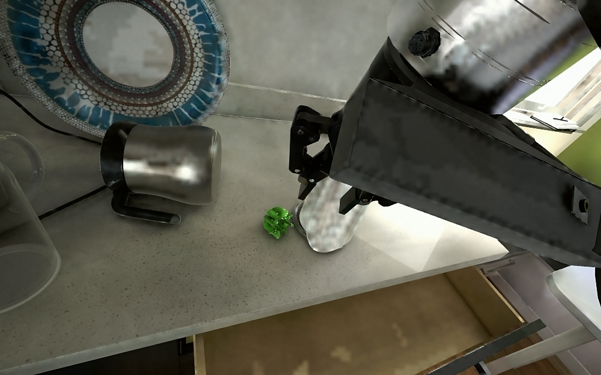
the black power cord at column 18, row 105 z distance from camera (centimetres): 50.5
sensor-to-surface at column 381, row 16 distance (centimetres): 79.5
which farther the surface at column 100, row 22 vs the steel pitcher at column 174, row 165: surface at column 100, row 22
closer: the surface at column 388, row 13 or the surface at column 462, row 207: surface at column 462, row 207
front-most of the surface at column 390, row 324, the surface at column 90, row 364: surface at column 90, row 364
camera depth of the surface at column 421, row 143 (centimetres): 9.6
